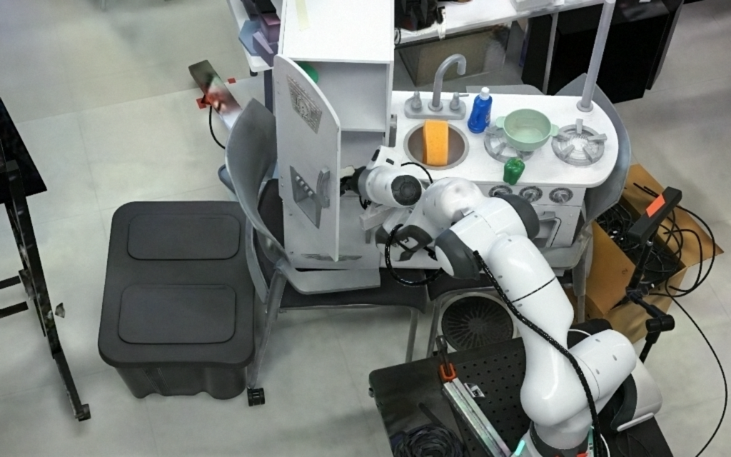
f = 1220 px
Which sits closer to the camera, the chair at [241, 159] or the toy fridge door at [299, 123], in this frame?
Answer:
the toy fridge door
Say the depth of the storage box lid at [178, 298]. (Unit: cm)
Answer:
approximately 344 centimeters
What depth would a depth sensor at the camera report for the light green bowl at [520, 126]? (Unit: cm)
Answer:
approximately 304 centimeters
How far is pixel [335, 230] from pixel [144, 375]? (Unit: cm)
Answer:
approximately 94 centimeters
What's the camera's distance to pixel [144, 375]? (Unit: cm)
Answer:
approximately 345 centimeters
Looking at this photo, what's the depth of pixel [335, 230]? (Unit: cm)
Answer:
approximately 282 centimeters
